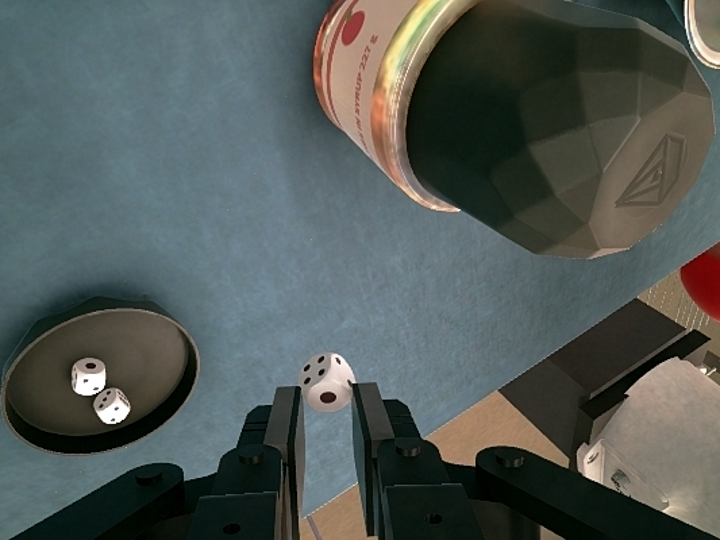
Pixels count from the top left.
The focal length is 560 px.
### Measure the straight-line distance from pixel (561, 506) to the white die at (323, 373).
0.070 m.

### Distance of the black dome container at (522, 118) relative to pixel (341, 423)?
0.274 m.

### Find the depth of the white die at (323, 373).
0.146 m.

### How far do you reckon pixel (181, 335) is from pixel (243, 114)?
0.107 m.

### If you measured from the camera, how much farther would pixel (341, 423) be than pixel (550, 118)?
0.230 m.

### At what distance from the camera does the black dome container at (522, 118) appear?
0.152 m.

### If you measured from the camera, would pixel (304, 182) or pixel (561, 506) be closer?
Pixel (561, 506).

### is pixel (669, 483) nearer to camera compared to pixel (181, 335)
Nope.

